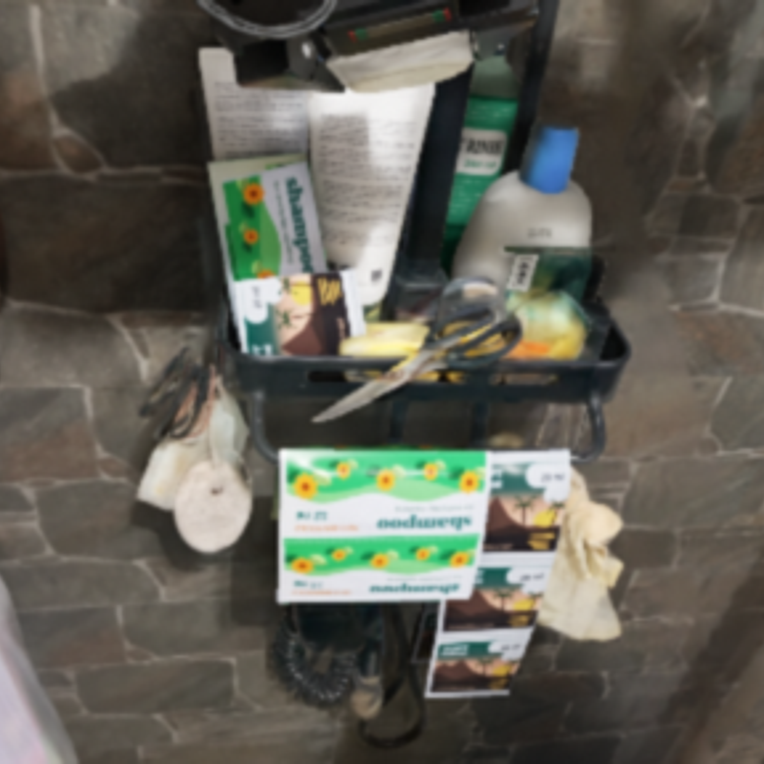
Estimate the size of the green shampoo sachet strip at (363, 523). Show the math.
True size ≈ 13.9 cm
Opposite edges: (279, 523), (485, 523)
Size in pixels = 485 - 279 = 206 px
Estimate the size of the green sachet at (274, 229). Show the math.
True size ≈ 6.9 cm
Opposite edges: (263, 170), (283, 275)
Size in pixels = sqrt((283 - 263)^2 + (275 - 170)^2) = 107 px
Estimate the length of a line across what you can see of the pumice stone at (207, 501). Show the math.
True size ≈ 5.8 cm
Opposite edges: (175, 501), (252, 501)
Size in pixels = 252 - 175 = 77 px
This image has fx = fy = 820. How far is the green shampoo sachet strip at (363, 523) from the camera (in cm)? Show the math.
Depth = focal length * true size / size in pixels = 820 * 13.9 / 206 = 55.3 cm
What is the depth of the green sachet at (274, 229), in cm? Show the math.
Depth = focal length * true size / size in pixels = 820 * 6.9 / 107 = 52.9 cm
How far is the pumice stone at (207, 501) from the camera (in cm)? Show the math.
Depth = focal length * true size / size in pixels = 820 * 5.8 / 77 = 61.8 cm
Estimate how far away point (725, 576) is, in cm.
103.2
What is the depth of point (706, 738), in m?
1.332
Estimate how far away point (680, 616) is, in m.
1.075
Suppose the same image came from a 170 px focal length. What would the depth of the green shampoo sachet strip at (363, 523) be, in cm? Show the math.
Depth = focal length * true size / size in pixels = 170 * 13.9 / 206 = 11.5 cm
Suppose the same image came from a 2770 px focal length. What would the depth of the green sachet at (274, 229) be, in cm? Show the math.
Depth = focal length * true size / size in pixels = 2770 * 6.9 / 107 = 178.6 cm
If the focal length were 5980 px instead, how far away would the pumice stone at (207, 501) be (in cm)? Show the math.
Depth = focal length * true size / size in pixels = 5980 * 5.8 / 77 = 450.4 cm
